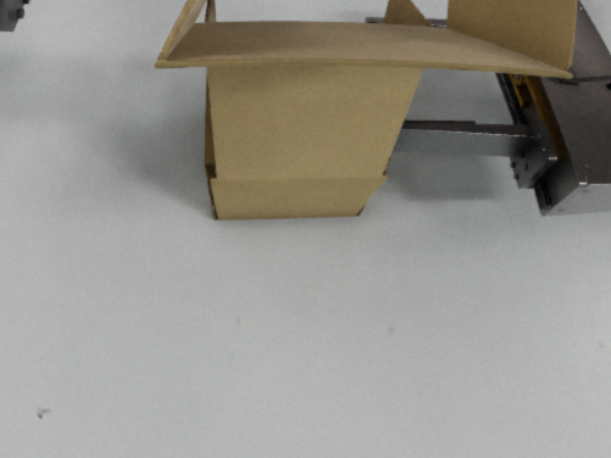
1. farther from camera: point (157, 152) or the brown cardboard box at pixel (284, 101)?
point (157, 152)
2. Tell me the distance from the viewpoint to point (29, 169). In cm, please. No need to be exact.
31
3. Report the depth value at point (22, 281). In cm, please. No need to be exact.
28
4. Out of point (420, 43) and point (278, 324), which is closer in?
point (420, 43)
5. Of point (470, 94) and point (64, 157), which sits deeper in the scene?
point (470, 94)
